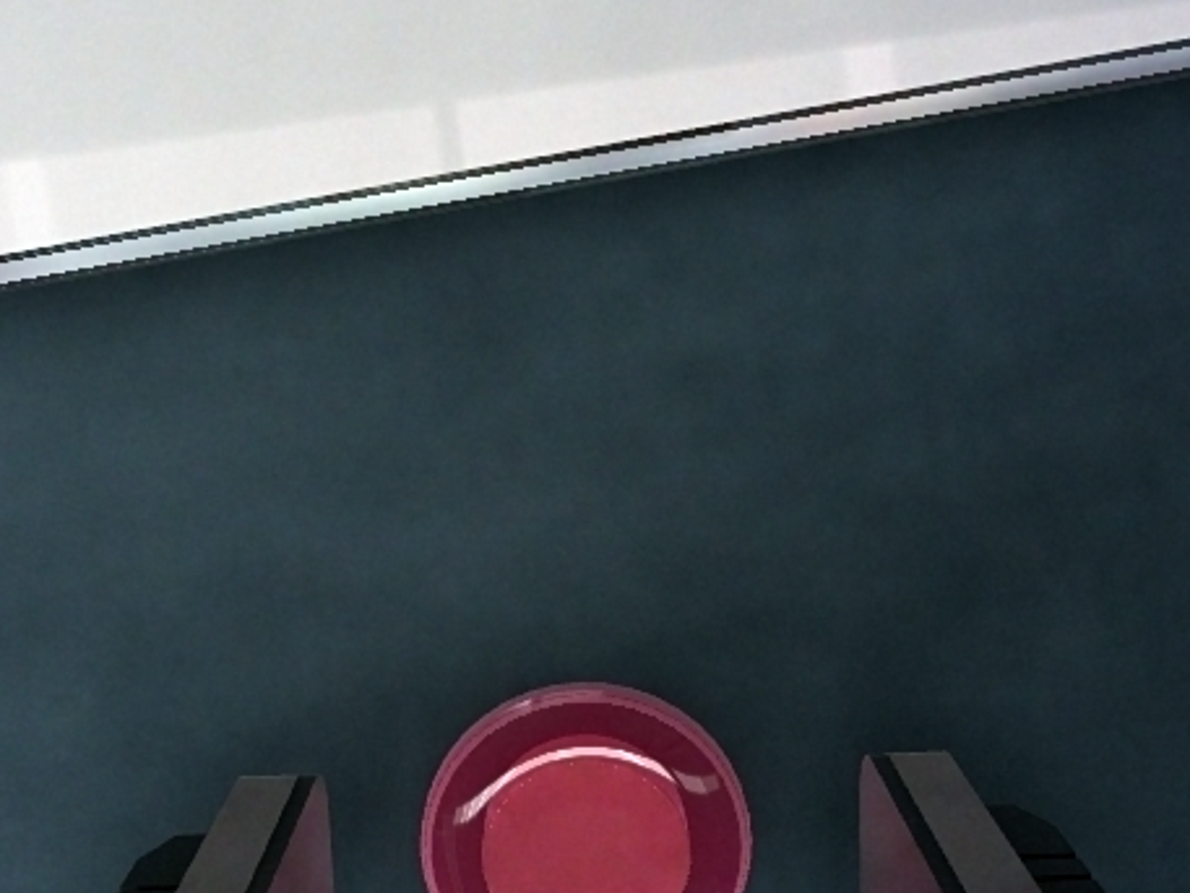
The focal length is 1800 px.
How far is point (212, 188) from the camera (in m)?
0.148
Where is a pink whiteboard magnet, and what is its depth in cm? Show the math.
Position in the image: (574, 774)
Edges: (421, 840), (752, 840)
Span in pixels = 752 - 421 = 331 px
Real span ≈ 3.0 cm
Depth = focal length * real span / span in pixels = 1800 * 3.0 / 331 = 16.3 cm
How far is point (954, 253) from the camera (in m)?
0.158
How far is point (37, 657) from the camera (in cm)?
16.6
